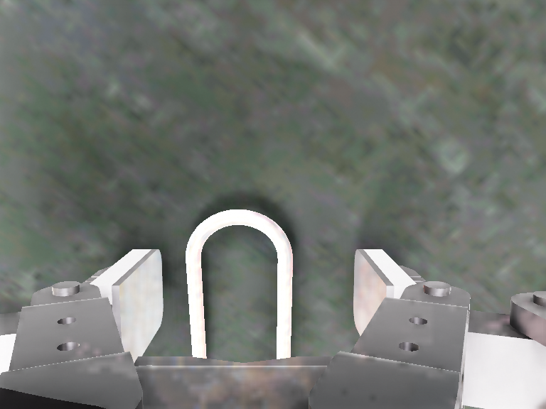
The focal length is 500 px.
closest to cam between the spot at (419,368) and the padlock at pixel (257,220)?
the spot at (419,368)

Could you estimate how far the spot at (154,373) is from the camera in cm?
6.6 centimeters

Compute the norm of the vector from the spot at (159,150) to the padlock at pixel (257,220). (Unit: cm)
3.3 centimeters

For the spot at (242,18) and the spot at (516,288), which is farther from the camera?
the spot at (516,288)

